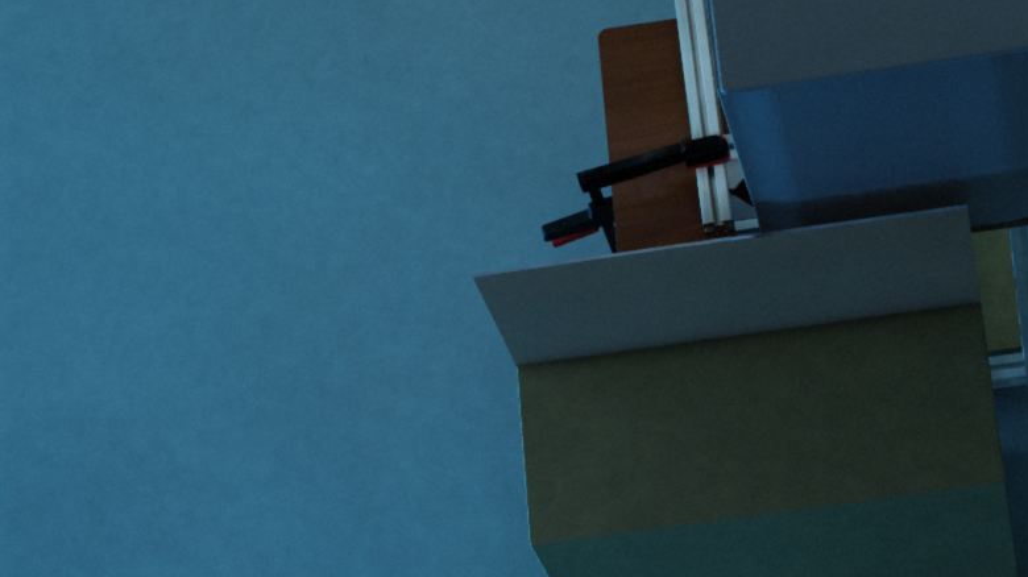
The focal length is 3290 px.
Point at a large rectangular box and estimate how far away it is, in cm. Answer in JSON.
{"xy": [709, 457], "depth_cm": 433.1}
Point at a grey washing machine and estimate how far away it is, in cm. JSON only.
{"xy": [883, 74], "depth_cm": 385.2}
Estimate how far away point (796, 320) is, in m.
4.38
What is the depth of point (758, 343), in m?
4.39
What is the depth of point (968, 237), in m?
4.18
